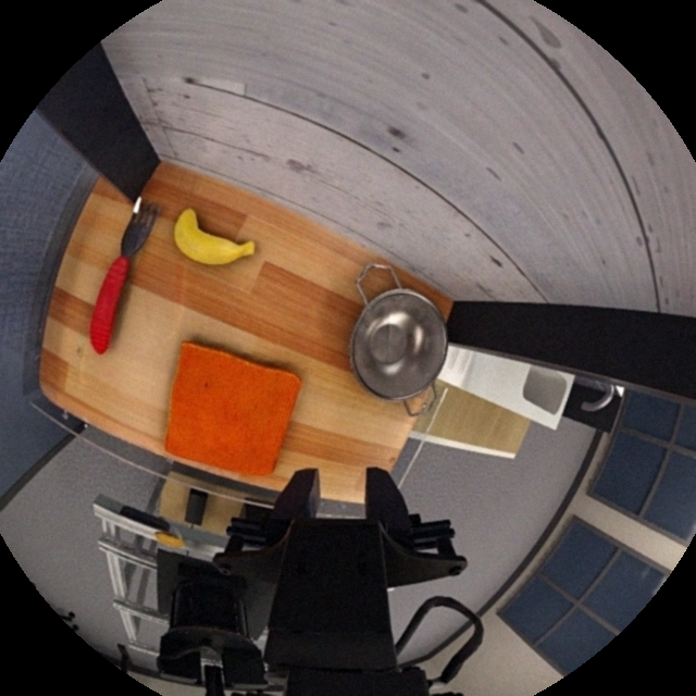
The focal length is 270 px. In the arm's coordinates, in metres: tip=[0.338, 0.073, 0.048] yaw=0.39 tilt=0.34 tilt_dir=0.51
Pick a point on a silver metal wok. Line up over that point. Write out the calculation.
Silver metal wok: at (400, 349)
Where the gripper would land: (305, 414)
Error right in the picture: about 0.094 m
Error up in the picture: about 0.055 m
Picture right, in the arm's axes = (cos(yaw), sin(yaw)) = (cos(0.39), sin(0.39)) = (0.925, 0.380)
Picture up, in the arm's axes = (-sin(yaw), cos(yaw)) = (-0.380, 0.925)
Move = error right * picture right + error up * picture up = 0.094 * (0.925, 0.380) + 0.055 * (-0.380, 0.925) = (0.066, 0.087) m
New position = tip + move = (0.338, 0.073) + (0.066, 0.087) = (0.404, 0.160) m
Length of the move = sqrt(0.066^2 + 0.087^2) = 0.109 m
Lined up to begin with (within 0.02 m)? 0.109 >= 0.02, so no
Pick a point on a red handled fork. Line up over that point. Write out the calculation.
Red handled fork: at (137, 237)
Where the gripper would land: (305, 414)
Error right in the picture: about -0.144 m
Error up in the picture: about 0.162 m
Picture right, in the arm's axes = (cos(yaw), sin(yaw)) = (cos(0.39), sin(0.39)) = (0.925, 0.380)
Picture up, in the arm's axes = (-sin(yaw), cos(yaw)) = (-0.380, 0.925)
Move = error right * picture right + error up * picture up = -0.144 * (0.925, 0.380) + 0.162 * (-0.380, 0.925) = (-0.195, 0.095) m
New position = tip + move = (0.338, 0.073) + (-0.195, 0.095) = (0.143, 0.168) m
Length of the move = sqrt((-0.195)^2 + 0.095^2) = 0.217 m
Lined up to begin with (within 0.02 m)? 0.217 >= 0.02, so no
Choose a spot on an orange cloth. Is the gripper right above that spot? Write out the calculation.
Orange cloth: at (206, 421)
Where the gripper would land: (305, 414)
Error right in the picture: about -0.087 m
Error up in the picture: about 0.006 m, after correcting for the viewing angle (in raw pixels, the point is below the landing spot)
Picture right, in the arm's axes = (cos(yaw), sin(yaw)) = (cos(0.39), sin(0.39)) = (0.925, 0.380)
Picture up, in the arm's axes = (-sin(yaw), cos(yaw)) = (-0.380, 0.925)
Move = error right * picture right + error up * picture up = -0.087 * (0.925, 0.380) + 0.006 * (-0.380, 0.925) = (-0.083, -0.028) m
New position = tip + move = (0.338, 0.073) + (-0.083, -0.028) = (0.255, 0.045) m
Length of the move = sqrt((-0.083)^2 + (-0.028)^2) = 0.088 m
Lined up (within 0.02 m)? 0.088 >= 0.02, so no
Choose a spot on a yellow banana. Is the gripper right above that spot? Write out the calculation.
Yellow banana: at (209, 245)
Where the gripper would land: (305, 414)
Error right in the picture: about -0.075 m
Error up in the picture: about 0.144 m
Picture right, in the arm's axes = (cos(yaw), sin(yaw)) = (cos(0.39), sin(0.39)) = (0.925, 0.380)
Picture up, in the arm's axes = (-sin(yaw), cos(yaw)) = (-0.380, 0.925)
Move = error right * picture right + error up * picture up = -0.075 * (0.925, 0.380) + 0.144 * (-0.380, 0.925) = (-0.124, 0.105) m
New position = tip + move = (0.338, 0.073) + (-0.124, 0.105) = (0.214, 0.178) m
Length of the move = sqrt((-0.124)^2 + 0.105^2) = 0.162 m
Lined up (within 0.02 m)? 0.162 >= 0.02, so no
